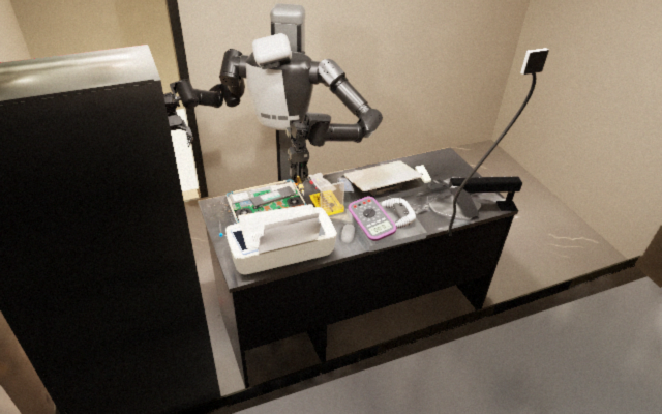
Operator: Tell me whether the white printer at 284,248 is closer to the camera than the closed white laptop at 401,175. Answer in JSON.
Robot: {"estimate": true}
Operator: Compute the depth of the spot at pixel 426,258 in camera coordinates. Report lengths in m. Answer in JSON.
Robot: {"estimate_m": 2.38}
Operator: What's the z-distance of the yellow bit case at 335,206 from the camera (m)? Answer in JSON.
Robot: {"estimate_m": 2.33}
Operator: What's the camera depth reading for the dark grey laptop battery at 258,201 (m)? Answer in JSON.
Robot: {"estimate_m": 2.34}
